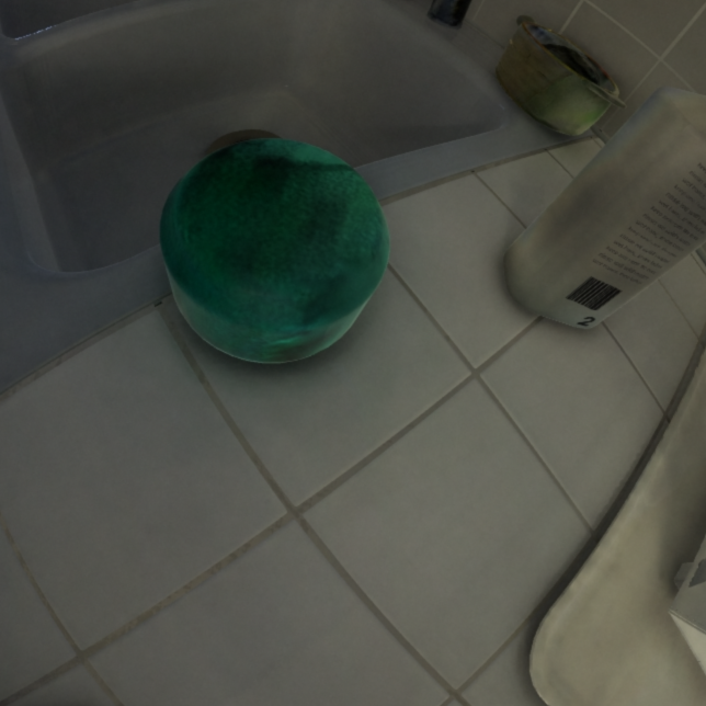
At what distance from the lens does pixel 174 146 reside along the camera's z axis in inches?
18.59

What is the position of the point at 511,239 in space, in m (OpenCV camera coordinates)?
(0.102, -0.074, 0.255)

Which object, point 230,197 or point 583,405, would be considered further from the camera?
point 583,405

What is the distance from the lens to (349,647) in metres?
0.14

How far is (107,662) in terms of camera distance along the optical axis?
11.5 cm

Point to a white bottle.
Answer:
[682,174]

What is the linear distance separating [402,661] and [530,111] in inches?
16.52

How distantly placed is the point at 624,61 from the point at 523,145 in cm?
18.7

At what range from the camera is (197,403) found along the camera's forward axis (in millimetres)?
168

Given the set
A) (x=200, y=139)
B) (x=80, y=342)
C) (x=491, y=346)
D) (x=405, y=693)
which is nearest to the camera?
(x=405, y=693)

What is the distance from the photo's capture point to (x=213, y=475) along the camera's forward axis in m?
0.16

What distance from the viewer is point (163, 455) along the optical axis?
0.16m

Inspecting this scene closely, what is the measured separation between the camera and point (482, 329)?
0.22 metres

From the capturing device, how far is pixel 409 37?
1.252 ft

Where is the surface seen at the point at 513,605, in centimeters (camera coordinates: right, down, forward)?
(7.3, 11.7, 16.3)

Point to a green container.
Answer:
[295,220]

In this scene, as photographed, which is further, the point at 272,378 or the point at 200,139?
the point at 200,139

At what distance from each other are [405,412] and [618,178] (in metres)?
0.15

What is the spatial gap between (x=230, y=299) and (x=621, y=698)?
28.0cm
